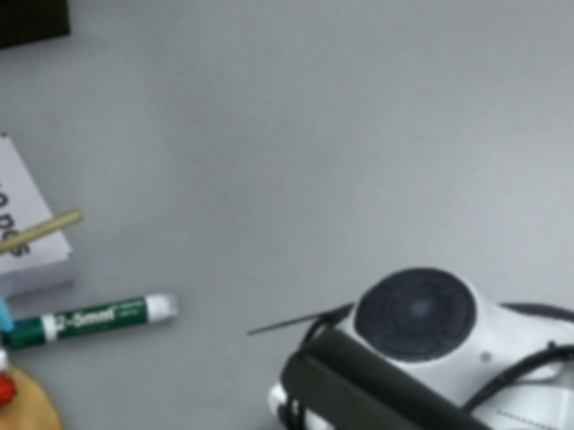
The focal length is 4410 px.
Prompt: What's nearer the camera in this picture, pixel (94, 308) or pixel (458, 374)?
Response: pixel (458, 374)

Prompt: What's nearer the camera in this picture, pixel (1, 202) or pixel (377, 293)?
Response: pixel (377, 293)

Prompt: the depth at pixel (535, 354) in m?
Response: 2.6

Prompt: Give me the range from the camera to pixel (375, 401). Use m.
Response: 2.3

